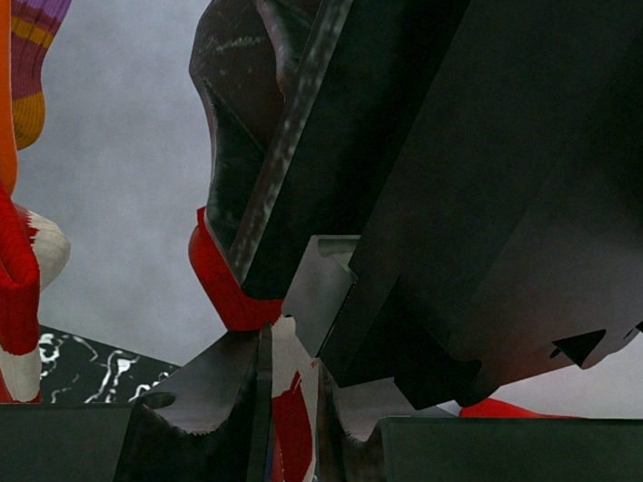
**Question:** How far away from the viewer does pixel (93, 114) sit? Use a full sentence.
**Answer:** The camera is separated from pixel (93, 114) by 46.5 cm.

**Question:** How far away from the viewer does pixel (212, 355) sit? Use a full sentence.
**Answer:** The camera is separated from pixel (212, 355) by 9.5 cm.

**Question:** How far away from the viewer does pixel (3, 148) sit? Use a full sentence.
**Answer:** The camera is separated from pixel (3, 148) by 9.9 cm.

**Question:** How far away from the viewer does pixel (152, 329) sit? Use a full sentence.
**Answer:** The camera is separated from pixel (152, 329) by 56.9 cm.

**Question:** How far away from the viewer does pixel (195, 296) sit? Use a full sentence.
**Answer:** The camera is separated from pixel (195, 296) by 55.8 cm.

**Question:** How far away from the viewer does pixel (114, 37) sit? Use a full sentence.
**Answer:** The camera is separated from pixel (114, 37) by 44.1 cm.

